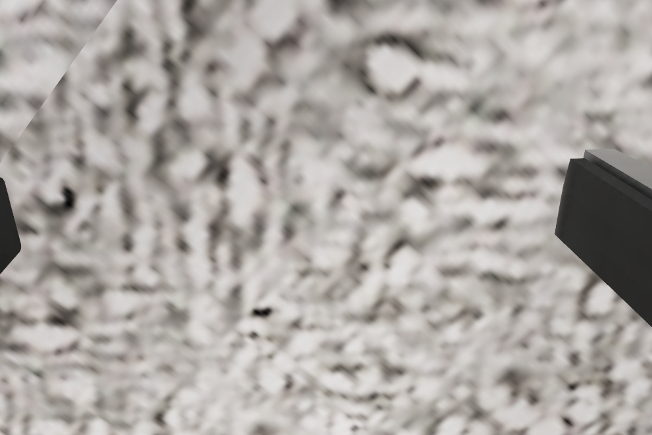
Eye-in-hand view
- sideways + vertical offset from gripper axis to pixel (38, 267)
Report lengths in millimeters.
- 91mm left and 73mm down
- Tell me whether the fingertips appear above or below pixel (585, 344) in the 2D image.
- above
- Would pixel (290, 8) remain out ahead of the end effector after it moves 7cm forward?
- yes
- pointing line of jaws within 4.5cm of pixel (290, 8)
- yes
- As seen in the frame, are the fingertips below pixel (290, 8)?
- yes
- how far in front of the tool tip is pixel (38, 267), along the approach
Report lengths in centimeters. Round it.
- 11cm
